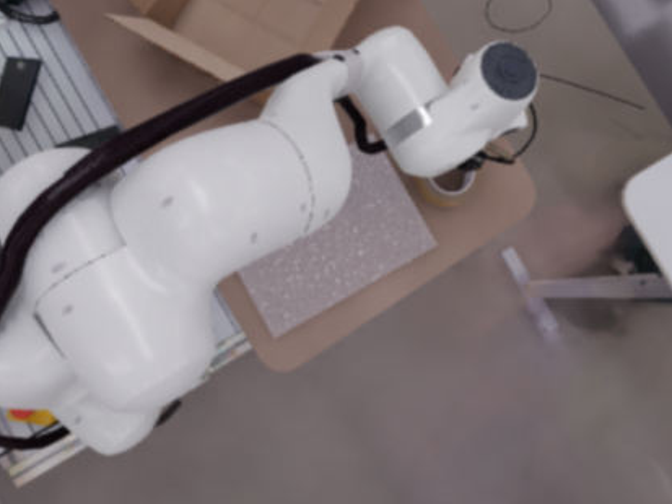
| depth to the spot at column 13, row 334 | 400 mm |
| farther from viewpoint the spot at column 129, row 241 vs the spot at column 601, row 15 | the spot at column 601, row 15 |
| depth reading for the spot at column 300, row 130 | 420 mm |
| depth reading for the spot at column 144, row 51 | 941 mm |
| the spot at column 215, row 176 distance from viewpoint | 359 mm |
| viewer distance to the spot at column 150, row 265 | 377 mm |
| the spot at column 144, row 51 ↔ the spot at column 129, row 241 distance | 697 mm |
